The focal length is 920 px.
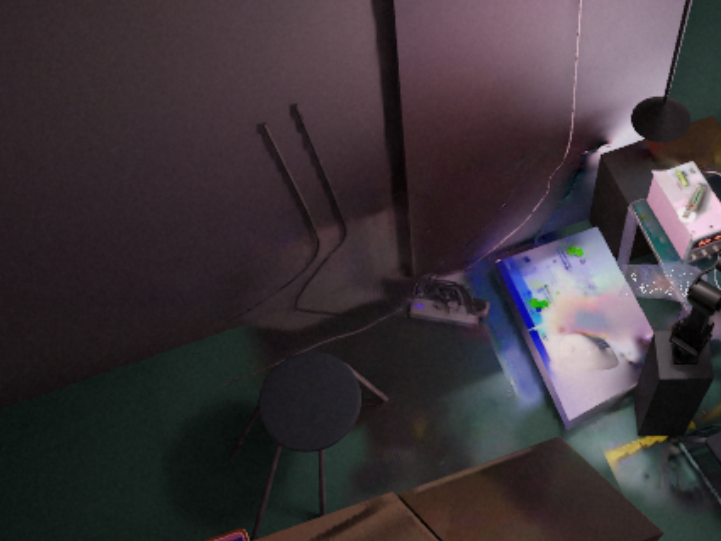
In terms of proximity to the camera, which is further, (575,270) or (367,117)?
(575,270)

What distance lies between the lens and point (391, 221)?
301.9 centimetres

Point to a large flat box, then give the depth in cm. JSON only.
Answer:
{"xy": [558, 282], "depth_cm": 308.4}

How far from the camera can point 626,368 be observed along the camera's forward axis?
293.0 centimetres

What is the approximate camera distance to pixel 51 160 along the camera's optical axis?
2276 millimetres

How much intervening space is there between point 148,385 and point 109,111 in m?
1.33

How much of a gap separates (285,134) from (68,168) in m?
0.57

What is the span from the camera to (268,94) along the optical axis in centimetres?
231.6

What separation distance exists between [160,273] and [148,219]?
0.986ft

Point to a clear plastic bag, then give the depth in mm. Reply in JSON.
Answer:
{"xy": [672, 280], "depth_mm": 2596}

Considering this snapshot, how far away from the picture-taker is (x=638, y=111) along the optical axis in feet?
6.26

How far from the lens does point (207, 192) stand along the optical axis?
2.58 meters

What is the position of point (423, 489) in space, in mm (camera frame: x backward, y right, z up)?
(-2675, 182, -636)

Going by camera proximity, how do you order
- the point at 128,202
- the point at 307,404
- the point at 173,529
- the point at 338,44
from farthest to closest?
the point at 173,529, the point at 307,404, the point at 128,202, the point at 338,44

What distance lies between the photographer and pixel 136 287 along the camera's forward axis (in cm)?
288.6

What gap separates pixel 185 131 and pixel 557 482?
1426mm

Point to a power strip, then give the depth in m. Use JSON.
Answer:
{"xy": [455, 314], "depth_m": 3.180}

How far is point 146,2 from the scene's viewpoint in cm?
195.3

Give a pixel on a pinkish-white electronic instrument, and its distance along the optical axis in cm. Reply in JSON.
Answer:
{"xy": [704, 236], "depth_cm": 250.2}

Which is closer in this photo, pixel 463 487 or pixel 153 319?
pixel 463 487

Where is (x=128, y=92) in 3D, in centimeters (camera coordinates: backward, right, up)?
(-216.0, -55.2, 42.3)
